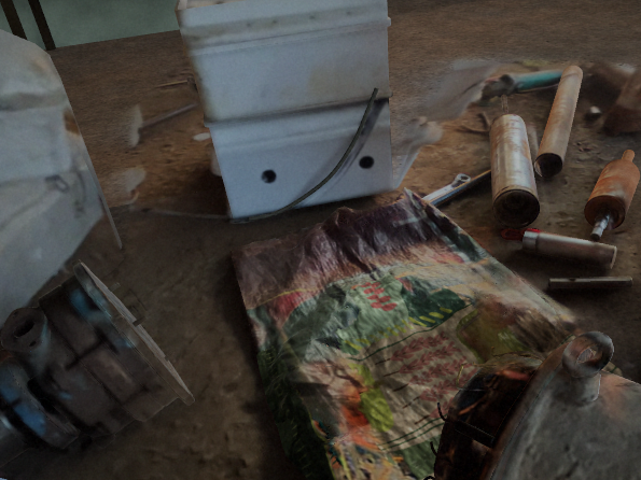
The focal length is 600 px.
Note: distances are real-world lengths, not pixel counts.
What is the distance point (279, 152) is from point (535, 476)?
1.01 meters

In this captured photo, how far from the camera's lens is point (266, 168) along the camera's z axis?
1392 millimetres

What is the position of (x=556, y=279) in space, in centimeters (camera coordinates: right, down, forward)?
(43.0, 7.2, 107.0)

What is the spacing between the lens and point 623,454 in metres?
0.46

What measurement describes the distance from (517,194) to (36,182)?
3.166ft

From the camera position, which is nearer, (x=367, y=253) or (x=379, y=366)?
(x=379, y=366)

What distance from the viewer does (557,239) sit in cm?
113.3

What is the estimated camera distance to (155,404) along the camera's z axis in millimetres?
889

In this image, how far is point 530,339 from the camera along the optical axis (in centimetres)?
96.5

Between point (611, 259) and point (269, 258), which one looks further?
point (269, 258)

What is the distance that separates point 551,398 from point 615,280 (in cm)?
63.1

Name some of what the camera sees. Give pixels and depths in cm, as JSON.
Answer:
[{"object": "thick metal cylinder", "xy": [521, 191], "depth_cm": 124.7}, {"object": "long metal tube", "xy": [553, 163], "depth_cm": 148.2}, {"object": "small steel cylinder", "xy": [532, 242], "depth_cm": 115.4}, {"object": "copper brown rotor", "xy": [614, 206], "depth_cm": 116.2}, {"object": "short pipe", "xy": [624, 280], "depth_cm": 104.3}]

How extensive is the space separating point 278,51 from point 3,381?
0.80 m

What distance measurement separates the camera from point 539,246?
3.772 feet

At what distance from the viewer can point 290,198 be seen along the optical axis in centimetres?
144.1

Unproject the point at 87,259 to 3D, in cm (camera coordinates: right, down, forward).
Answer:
(-47.9, 4.1, 126.9)

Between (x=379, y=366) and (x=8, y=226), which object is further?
(x=8, y=226)

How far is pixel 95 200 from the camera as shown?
4.178 ft
